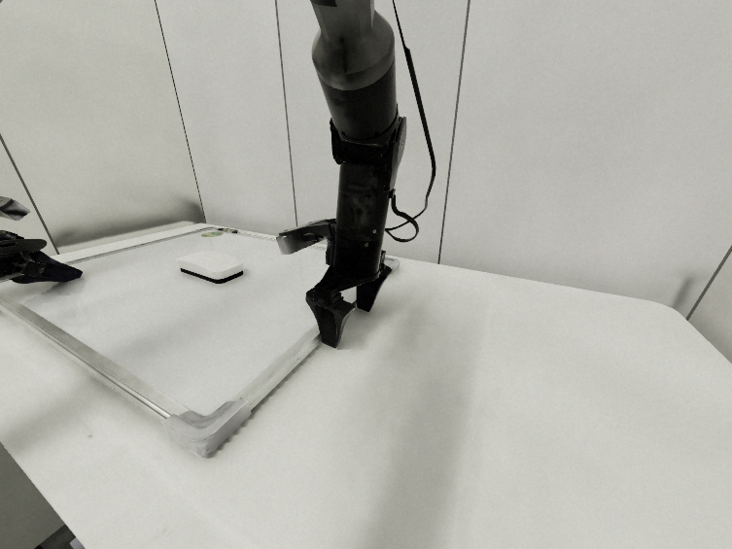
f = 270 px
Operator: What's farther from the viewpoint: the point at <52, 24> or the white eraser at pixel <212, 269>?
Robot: point at <52, 24>
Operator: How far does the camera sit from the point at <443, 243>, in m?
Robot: 0.609
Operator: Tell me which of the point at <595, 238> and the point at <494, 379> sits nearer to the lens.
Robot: point at <494, 379>
